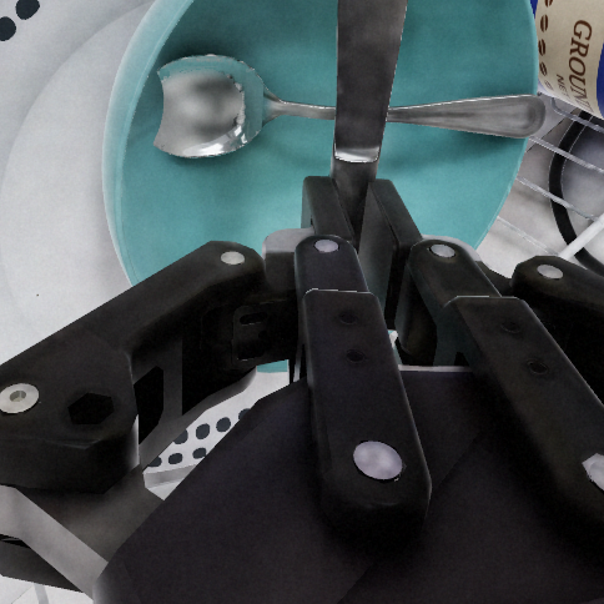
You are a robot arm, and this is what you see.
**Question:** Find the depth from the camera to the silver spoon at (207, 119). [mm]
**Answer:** 252

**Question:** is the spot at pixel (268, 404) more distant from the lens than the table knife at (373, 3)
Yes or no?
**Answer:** no

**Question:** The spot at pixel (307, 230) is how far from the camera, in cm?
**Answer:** 14.3

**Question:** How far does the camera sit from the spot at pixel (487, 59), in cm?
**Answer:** 25.9

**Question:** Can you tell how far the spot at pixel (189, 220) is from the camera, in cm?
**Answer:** 26.9

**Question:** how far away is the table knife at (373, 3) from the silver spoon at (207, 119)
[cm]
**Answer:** 12.4

